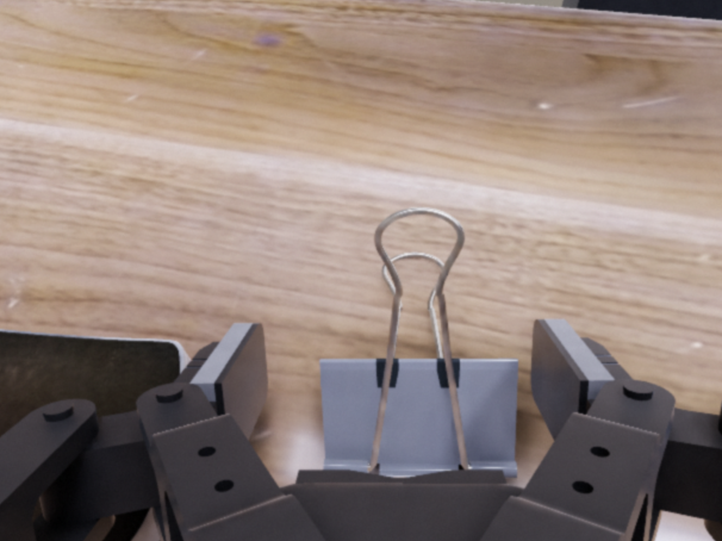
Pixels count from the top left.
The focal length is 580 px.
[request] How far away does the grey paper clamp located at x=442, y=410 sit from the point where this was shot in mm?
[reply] 151
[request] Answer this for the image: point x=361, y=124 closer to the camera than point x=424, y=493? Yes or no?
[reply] no
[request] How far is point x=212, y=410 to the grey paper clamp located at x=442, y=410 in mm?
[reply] 68
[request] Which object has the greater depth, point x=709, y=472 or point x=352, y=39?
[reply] point x=352, y=39
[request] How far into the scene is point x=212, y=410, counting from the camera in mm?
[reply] 104
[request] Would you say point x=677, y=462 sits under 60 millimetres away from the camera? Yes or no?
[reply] no
